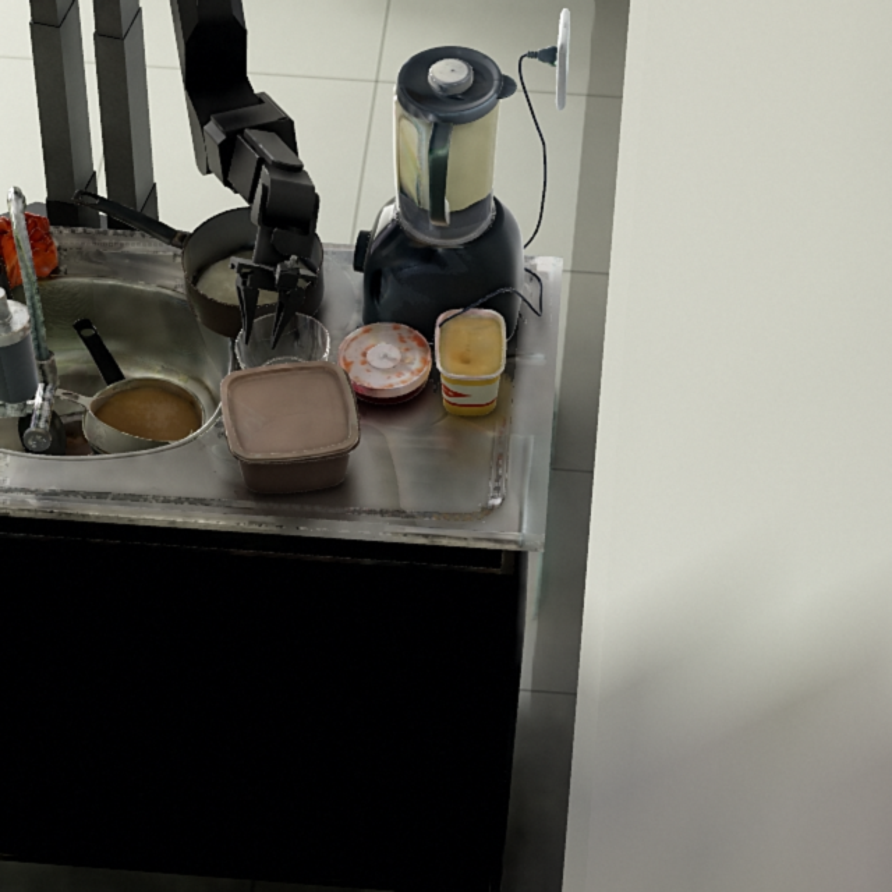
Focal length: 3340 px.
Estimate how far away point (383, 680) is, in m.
4.327
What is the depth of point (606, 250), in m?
5.701
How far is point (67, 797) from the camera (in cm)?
457.2
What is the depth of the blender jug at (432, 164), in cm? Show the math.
Actual span ≈ 12.9 cm
Opposite edges: (393, 163), (494, 168)
Apparent span = √((494 − 393)² + (168 − 163)²) = 101 px
Depth = focal length × actual span ÷ apparent span = 3340 × 12.9 ÷ 101 = 426.6 cm
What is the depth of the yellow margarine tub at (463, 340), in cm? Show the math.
Actual span ≈ 8.6 cm
Opposite edges: (436, 362), (504, 362)
Apparent span = 504 − 436 = 68 px
Depth = focal length × actual span ÷ apparent span = 3340 × 8.6 ÷ 68 = 422.4 cm
